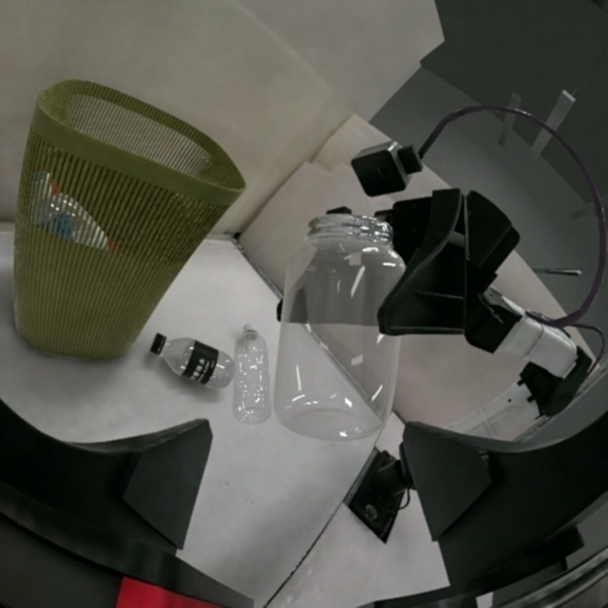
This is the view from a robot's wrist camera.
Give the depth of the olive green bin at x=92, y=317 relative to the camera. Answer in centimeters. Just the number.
29.6

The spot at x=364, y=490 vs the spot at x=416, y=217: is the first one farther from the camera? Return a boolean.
true

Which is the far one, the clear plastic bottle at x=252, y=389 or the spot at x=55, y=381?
clear plastic bottle at x=252, y=389

